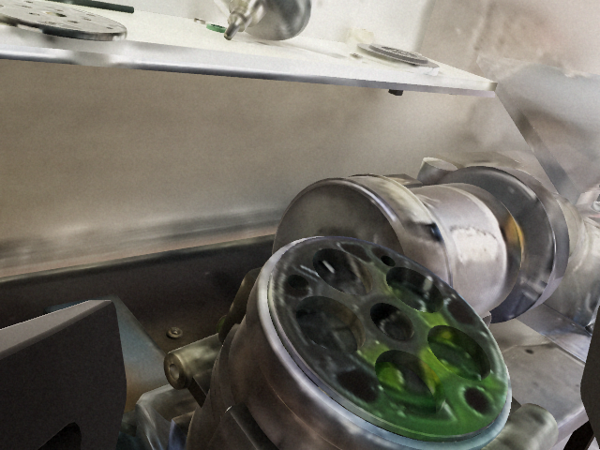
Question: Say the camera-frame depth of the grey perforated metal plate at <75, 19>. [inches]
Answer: About 16.0 in

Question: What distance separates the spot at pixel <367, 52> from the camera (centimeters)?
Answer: About 66.0 cm

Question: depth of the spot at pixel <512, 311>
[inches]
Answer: About 25.6 in

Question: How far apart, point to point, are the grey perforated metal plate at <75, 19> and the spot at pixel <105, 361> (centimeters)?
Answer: About 39.7 cm

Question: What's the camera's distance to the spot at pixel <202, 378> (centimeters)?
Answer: About 27.8 cm

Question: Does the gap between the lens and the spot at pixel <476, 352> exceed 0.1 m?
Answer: Yes

